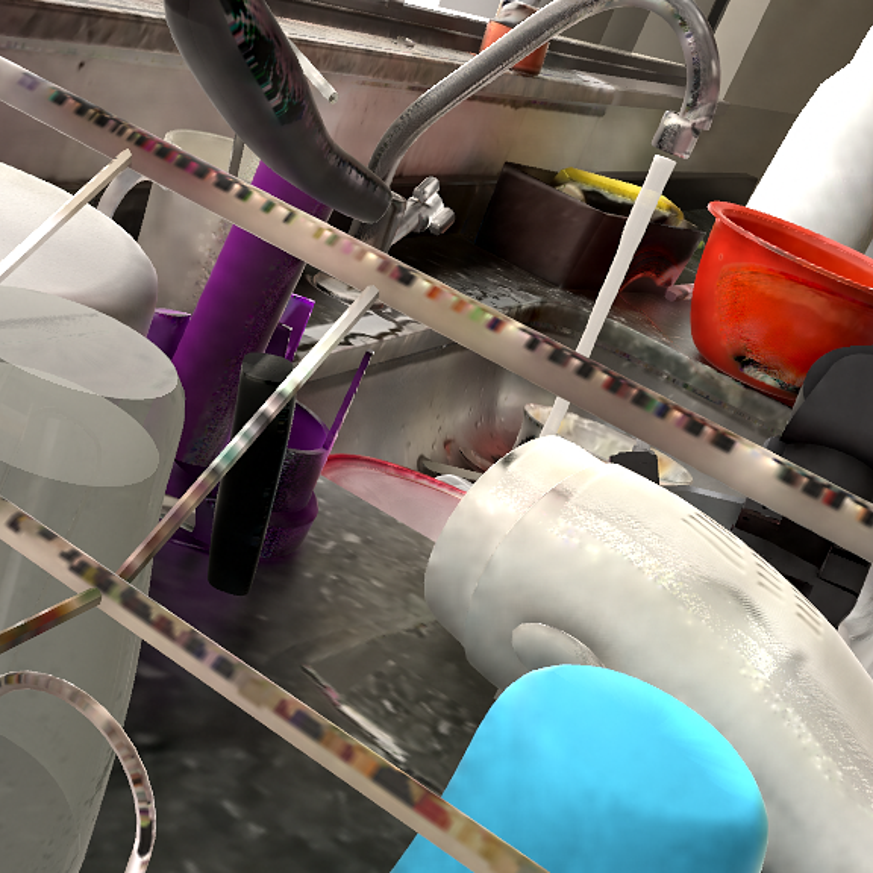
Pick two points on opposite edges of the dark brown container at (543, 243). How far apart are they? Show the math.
Physical size ≈ 7.2 cm
Opposite edges: (529, 272), (568, 195)
Apparent size = sqrt((568 - 529)^2 + (272 - 195)^2) = 86 px
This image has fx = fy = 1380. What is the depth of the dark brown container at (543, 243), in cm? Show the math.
Depth = focal length * physical size / apparent size = 1380 * 7.2 / 86 = 115.5 cm
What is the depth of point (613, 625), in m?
0.45
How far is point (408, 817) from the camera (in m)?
0.12
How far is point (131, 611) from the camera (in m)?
0.13
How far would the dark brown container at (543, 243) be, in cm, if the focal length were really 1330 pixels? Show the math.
Depth = focal length * physical size / apparent size = 1330 * 7.2 / 86 = 111.3 cm
